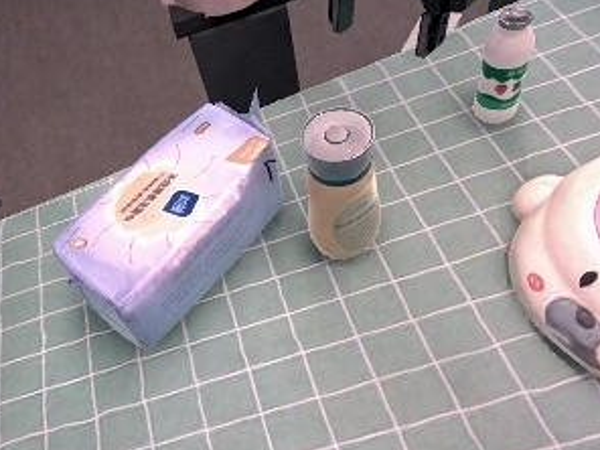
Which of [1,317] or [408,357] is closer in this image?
[408,357]

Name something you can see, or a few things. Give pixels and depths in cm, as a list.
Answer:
- beige sauce bottle (355, 205): 45.5 cm
- small white drink bottle (499, 45): 51.1 cm

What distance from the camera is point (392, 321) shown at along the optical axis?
0.483 m

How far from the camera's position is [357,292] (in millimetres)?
500

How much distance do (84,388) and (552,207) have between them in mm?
425

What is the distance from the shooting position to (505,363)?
1.498 ft

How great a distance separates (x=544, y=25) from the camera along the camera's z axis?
0.653m

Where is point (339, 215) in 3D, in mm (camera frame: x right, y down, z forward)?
(27, -7, 457)

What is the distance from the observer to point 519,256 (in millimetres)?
480

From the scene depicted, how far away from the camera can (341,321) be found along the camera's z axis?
48.7 cm

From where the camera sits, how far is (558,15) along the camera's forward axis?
0.658 metres

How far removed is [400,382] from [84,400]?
271 millimetres

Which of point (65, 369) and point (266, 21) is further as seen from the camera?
point (266, 21)

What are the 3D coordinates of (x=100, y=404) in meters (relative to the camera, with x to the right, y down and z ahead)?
(-0.180, 0.161, 0.460)

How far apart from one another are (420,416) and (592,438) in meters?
0.108

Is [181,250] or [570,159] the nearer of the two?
[181,250]

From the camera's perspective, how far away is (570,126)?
0.576 metres

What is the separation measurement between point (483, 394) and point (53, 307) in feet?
1.287
